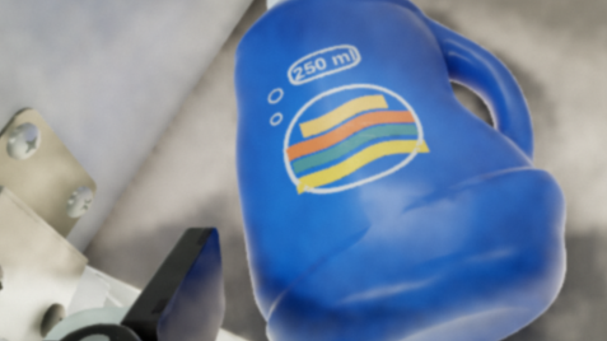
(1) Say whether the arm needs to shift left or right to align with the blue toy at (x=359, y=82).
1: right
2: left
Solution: 2
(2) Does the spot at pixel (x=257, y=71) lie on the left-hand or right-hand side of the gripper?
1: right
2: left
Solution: 2
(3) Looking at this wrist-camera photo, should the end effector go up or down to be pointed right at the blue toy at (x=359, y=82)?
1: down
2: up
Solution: 2
